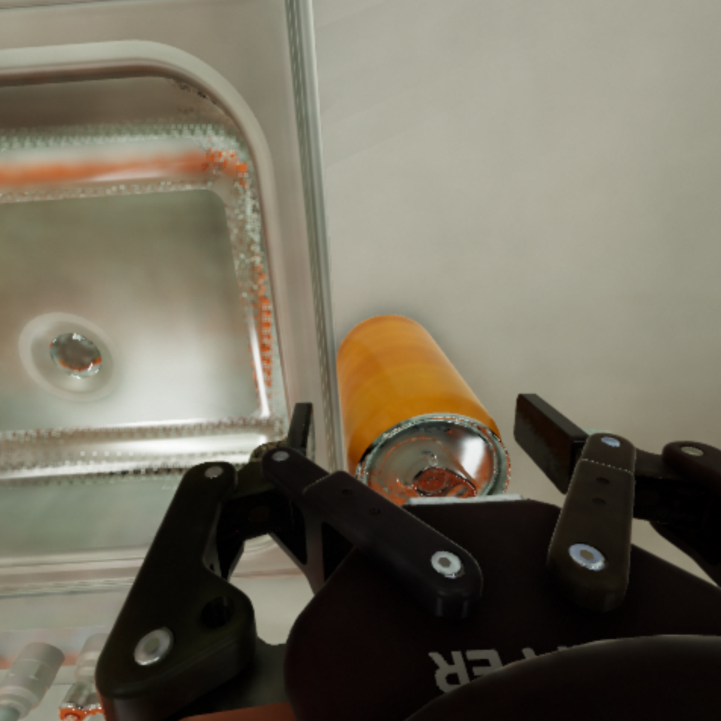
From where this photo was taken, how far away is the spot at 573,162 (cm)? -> Somewhere near 19 centimetres.
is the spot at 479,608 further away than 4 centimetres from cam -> yes
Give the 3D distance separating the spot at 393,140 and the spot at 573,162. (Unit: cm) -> Somewhere around 9 centimetres.
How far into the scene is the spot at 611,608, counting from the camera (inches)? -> 3 inches or so.
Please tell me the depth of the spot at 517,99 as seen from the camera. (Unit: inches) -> 7 inches.
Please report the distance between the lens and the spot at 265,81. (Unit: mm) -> Somewhere near 163 millimetres.
